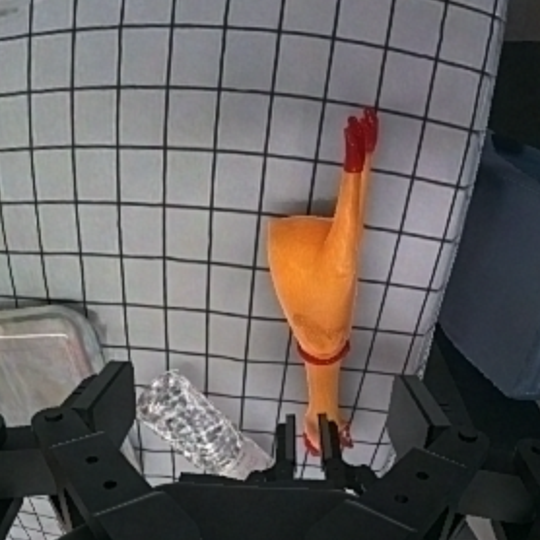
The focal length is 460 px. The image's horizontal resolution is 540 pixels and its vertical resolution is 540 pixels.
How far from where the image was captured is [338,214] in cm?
28.2

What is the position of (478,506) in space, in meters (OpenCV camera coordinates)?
(0.052, 0.056, 0.093)

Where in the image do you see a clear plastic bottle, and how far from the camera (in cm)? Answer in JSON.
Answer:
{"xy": [189, 424], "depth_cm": 39.1}

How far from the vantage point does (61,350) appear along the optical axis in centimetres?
41.9

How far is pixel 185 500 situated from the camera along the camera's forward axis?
7.4 centimetres

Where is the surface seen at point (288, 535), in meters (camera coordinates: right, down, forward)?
(0.003, 0.043, 0.067)

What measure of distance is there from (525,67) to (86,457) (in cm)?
64.8

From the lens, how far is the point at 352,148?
25.8 centimetres

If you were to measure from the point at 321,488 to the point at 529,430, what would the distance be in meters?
0.619

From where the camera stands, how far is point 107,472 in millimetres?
72

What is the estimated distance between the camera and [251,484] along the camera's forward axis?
0.082 m

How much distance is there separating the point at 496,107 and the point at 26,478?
69.7cm

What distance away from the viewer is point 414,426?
0.117 metres

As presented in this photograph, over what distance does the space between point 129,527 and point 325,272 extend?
252 millimetres

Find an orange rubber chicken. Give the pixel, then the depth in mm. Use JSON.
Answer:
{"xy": [323, 313], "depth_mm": 318}

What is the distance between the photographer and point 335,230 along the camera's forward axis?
0.287 metres
